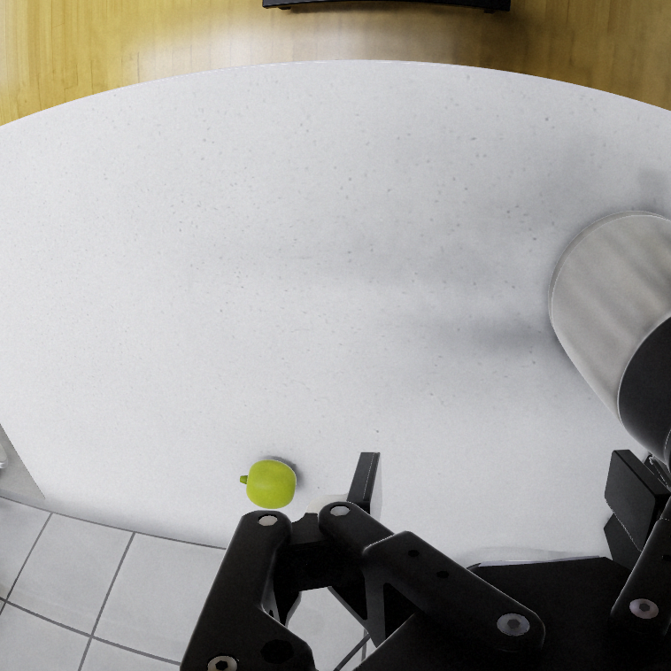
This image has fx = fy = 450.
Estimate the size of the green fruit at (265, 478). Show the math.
Actual size: about 6.0 cm
Edge pixels: (252, 464), (288, 503)
Size in pixels = sqrt((288 - 252)^2 + (503 - 464)^2) = 53 px
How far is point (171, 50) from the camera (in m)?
0.84
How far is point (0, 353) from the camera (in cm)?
41.5
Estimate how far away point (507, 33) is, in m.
0.83
